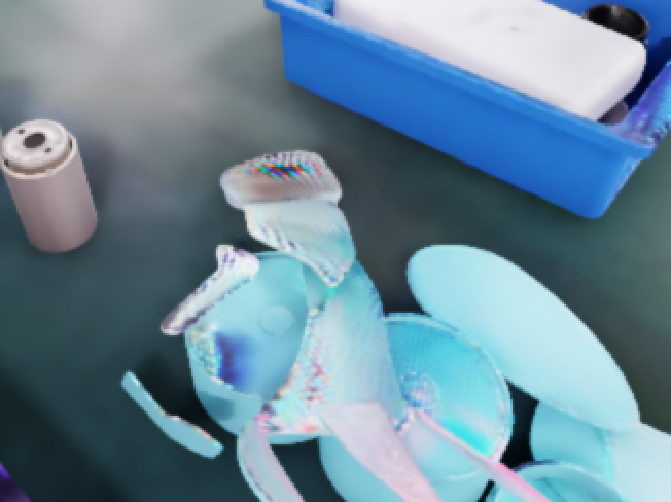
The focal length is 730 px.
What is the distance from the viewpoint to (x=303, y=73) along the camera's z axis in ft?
1.29

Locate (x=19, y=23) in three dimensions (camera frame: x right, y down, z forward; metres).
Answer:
(-0.201, -0.144, 0.435)

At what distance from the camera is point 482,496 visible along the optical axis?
10.50 inches

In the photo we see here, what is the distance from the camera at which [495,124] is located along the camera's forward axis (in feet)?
1.11

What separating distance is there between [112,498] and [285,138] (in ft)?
0.63

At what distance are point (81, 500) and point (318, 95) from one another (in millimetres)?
235

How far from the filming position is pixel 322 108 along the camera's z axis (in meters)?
0.39

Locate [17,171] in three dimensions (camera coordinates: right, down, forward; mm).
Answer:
(-130, -33, 287)

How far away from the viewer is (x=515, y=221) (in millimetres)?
346

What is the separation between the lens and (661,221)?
350 mm

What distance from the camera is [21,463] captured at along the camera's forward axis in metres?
0.26

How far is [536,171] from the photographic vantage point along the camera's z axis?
345 millimetres

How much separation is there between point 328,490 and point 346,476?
17 mm
